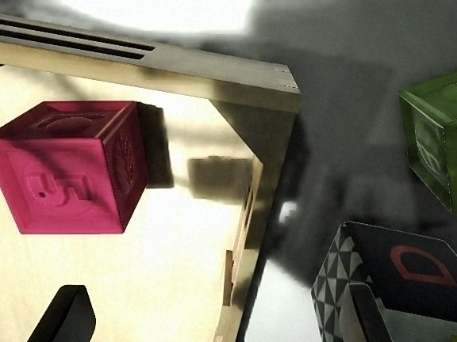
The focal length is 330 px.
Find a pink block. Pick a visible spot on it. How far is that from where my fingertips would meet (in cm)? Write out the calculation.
Where the fingertips would meet: at (219, 272), depth ≈ 12.5 cm
Pink block: at (91, 147), depth ≈ 14.9 cm
Ahead = object depth - fingertip depth = 14.9 - 12.5 = 2.4 cm
Right of the fingertips ≈ -5.9 cm
Down from the fingertips ≈ -4.9 cm
Distance = sqrt(ahead^2 + right^2 + down^2) = sqrt(2.4^2 + (-5.9)^2 + (-4.9)^2) = 8.0 cm
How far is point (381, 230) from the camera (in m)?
0.229
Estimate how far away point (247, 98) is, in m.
0.140
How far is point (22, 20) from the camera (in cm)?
16.6
